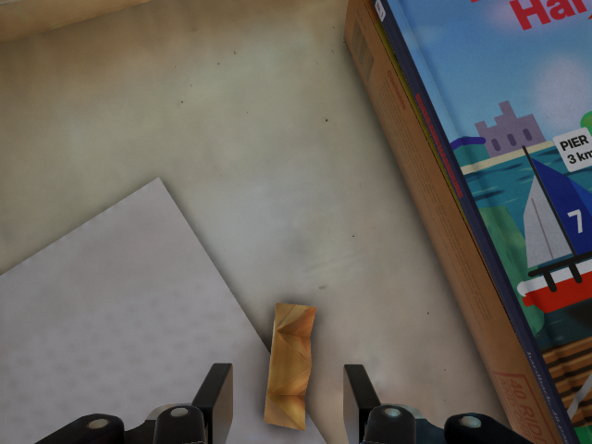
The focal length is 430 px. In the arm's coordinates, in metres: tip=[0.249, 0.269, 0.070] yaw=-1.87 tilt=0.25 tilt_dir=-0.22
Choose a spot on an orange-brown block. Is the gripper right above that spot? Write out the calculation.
Orange-brown block: at (301, 321)
Spot straight below the gripper: (293, 369)
Gap right in the image ≈ 0.004 m
Gap up in the image ≈ 0.024 m
Image right, in the arm's axes = (cos(yaw), sin(yaw)) = (cos(-1.87), sin(-1.87)) = (-0.295, -0.956)
Image up, in the arm's axes = (-sin(yaw), cos(yaw)) = (0.956, -0.295)
Move = gap right * image right + gap up * image up = 0.004 * (-0.295, -0.956) + 0.024 * (0.956, -0.295) = (0.022, -0.011) m
Target = tip + move = (0.249, 0.269) + (0.022, -0.011) = (0.271, 0.258) m
Length of the move = sqrt(0.022^2 + (-0.011)^2) = 0.025 m
Lined up (within 0.02 m)? 0.025 >= 0.02, so no
